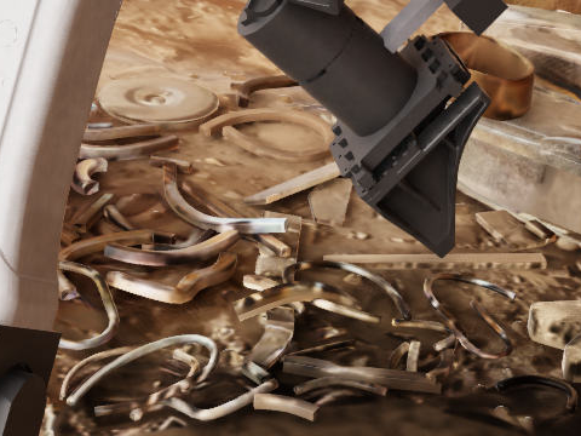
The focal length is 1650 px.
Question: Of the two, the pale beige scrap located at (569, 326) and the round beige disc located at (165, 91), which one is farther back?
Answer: the round beige disc

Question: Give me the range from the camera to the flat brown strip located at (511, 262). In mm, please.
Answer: 1094 millimetres

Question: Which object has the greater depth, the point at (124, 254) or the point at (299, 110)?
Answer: the point at (299, 110)

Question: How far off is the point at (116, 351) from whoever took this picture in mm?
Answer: 959 millimetres

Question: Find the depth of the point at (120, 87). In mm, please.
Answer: 1314 millimetres

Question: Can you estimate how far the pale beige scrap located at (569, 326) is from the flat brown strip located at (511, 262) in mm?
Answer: 104 millimetres

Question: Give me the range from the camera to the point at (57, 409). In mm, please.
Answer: 910 millimetres

